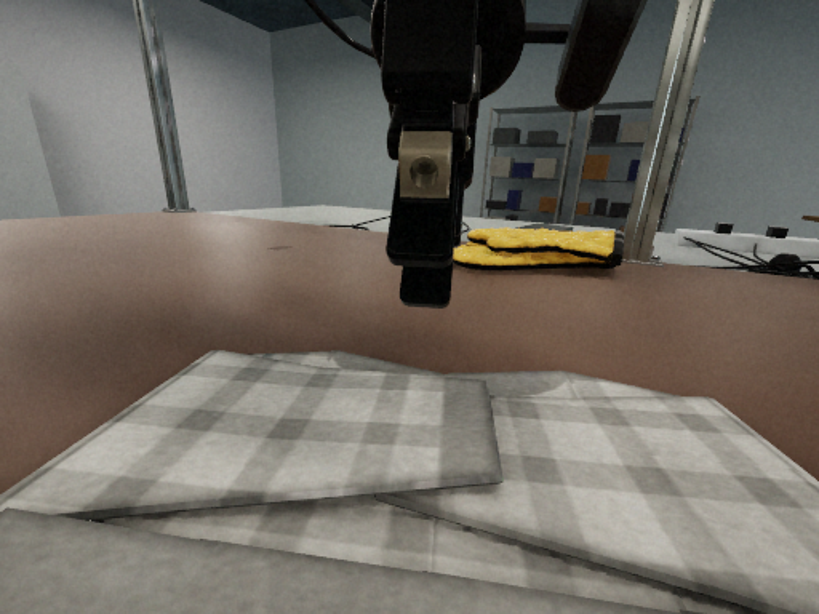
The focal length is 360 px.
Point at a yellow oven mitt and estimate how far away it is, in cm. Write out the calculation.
Pixel: (608, 240)
Edge pixels: (478, 243), (623, 248)
Size in pixels = sqrt((623 - 478)**2 + (248 - 243)**2) = 145 px
Physical size ~ 19.5 cm
Depth = focal length * physical size / size in pixels = 360 * 19.5 / 145 = 48.4 cm
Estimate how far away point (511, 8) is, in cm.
15.8
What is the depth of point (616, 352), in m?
0.261
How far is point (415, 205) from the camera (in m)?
0.121
